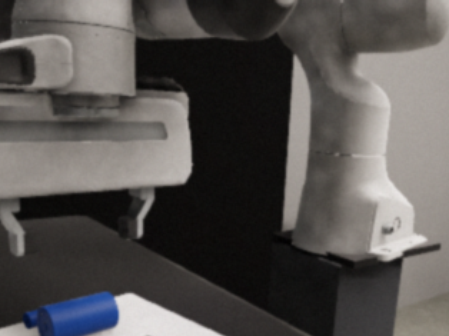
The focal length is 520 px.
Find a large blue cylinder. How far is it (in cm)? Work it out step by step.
Position in the image: (52, 318)
Edge pixels: (37, 328), (118, 308)
Size in pixels = sqrt((118 - 37)^2 + (328 - 308)^2) = 83 px
Actual size: about 6.6 cm
Distance from the camera = focal length * actual size / size in pixels = 520 * 6.6 / 83 = 41.3 cm
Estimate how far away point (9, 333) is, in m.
0.44
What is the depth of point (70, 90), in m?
0.36
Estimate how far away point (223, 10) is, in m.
0.37
